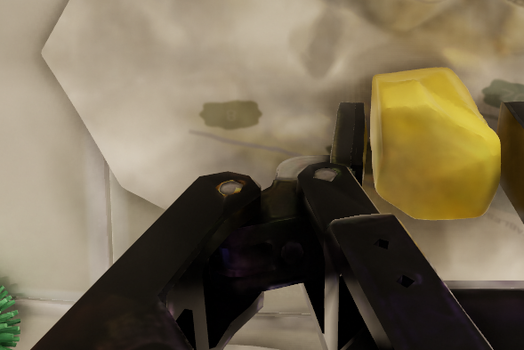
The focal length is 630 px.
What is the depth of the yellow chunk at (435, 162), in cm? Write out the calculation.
Real span ≈ 3.9 cm
Endpoints: (435, 67), (435, 219)
Apparent span = 219 − 67 = 152 px
Depth = focal length × real span / apparent span = 630 × 3.9 / 152 = 16.2 cm
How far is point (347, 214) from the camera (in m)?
0.110
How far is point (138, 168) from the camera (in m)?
0.172
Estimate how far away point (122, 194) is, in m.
0.190
